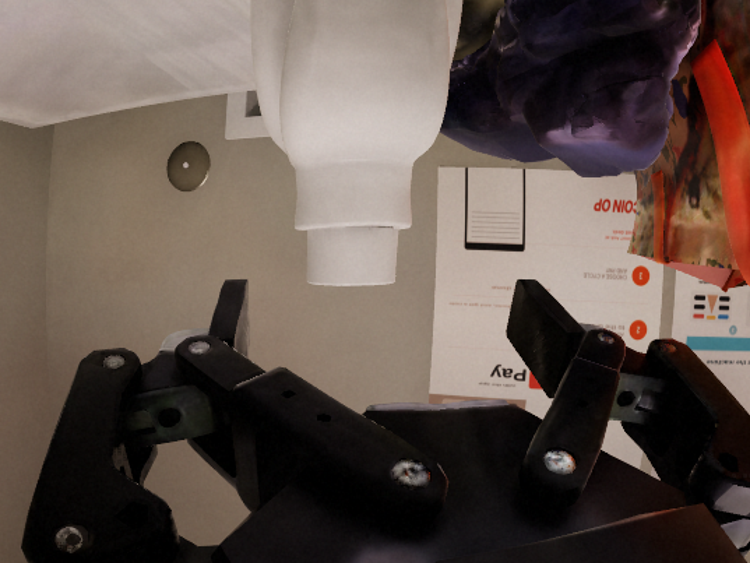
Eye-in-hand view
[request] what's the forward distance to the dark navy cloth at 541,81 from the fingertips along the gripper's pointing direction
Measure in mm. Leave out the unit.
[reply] 227
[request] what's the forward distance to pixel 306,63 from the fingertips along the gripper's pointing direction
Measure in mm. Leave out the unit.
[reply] 35
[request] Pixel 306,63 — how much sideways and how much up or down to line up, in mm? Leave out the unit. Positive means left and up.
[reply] [22, 72]
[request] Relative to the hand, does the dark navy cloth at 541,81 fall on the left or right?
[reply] right
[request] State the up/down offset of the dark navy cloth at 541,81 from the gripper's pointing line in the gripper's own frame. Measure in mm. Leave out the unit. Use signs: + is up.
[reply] 67
